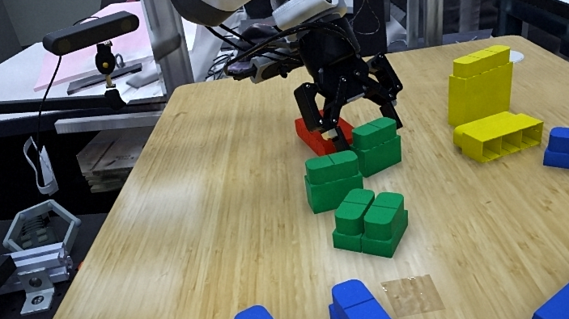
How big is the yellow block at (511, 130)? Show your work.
True size ≈ 10.5 cm
Edge pixels: (460, 147), (542, 121)
Apparent size = sqrt((542 - 460)^2 + (147 - 121)^2) = 86 px
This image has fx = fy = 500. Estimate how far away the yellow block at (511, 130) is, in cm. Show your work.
Depth = focal length * true size / apparent size = 500 * 10.5 / 86 = 61.0 cm
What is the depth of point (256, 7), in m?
1.986
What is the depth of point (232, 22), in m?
2.048
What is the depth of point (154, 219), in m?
0.642
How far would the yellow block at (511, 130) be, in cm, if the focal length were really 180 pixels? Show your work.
Depth = focal length * true size / apparent size = 180 * 10.5 / 86 = 22.0 cm
